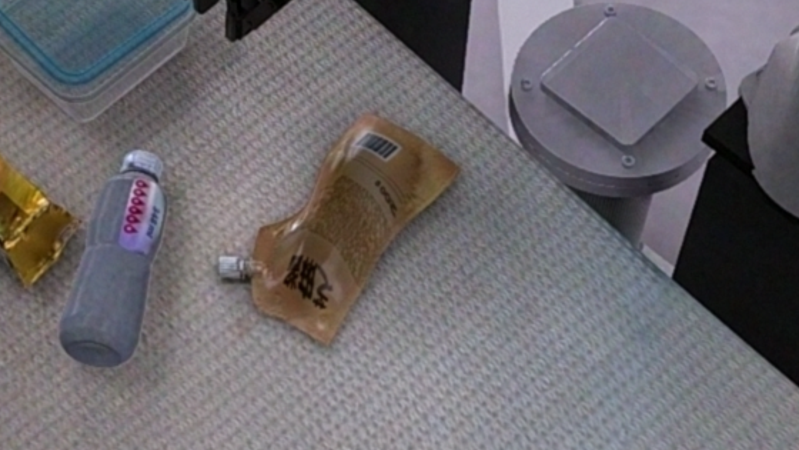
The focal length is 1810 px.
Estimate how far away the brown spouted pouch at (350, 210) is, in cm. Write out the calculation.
Real size ≈ 18.3 cm
Opposite edges: (272, 316), (410, 132)
Size in the image = √((410 - 272)² + (316 - 132)²) = 230 px
Depth = focal length × real size / size in the image = 1810 × 18.3 / 230 = 144.0 cm
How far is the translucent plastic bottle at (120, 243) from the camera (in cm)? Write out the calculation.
Real size ≈ 15.0 cm
Opposite edges: (90, 366), (139, 170)
Size in the image = √((139 - 90)² + (366 - 170)²) = 202 px
Depth = focal length × real size / size in the image = 1810 × 15.0 / 202 = 134.4 cm
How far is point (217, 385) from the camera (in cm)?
130.7
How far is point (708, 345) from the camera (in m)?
1.325
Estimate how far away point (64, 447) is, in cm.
127.9
